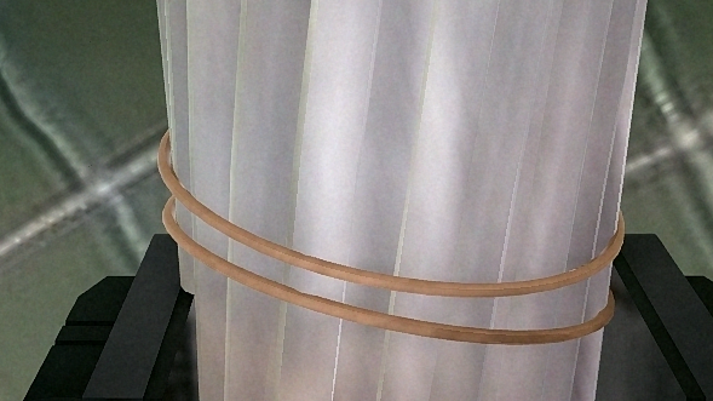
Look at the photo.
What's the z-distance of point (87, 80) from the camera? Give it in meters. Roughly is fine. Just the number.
0.20
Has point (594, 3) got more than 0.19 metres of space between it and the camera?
no
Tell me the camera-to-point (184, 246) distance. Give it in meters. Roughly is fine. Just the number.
0.10
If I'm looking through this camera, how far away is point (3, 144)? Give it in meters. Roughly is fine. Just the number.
0.20
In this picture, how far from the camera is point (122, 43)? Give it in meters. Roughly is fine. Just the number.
0.19
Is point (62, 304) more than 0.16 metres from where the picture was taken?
yes
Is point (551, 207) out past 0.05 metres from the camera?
yes
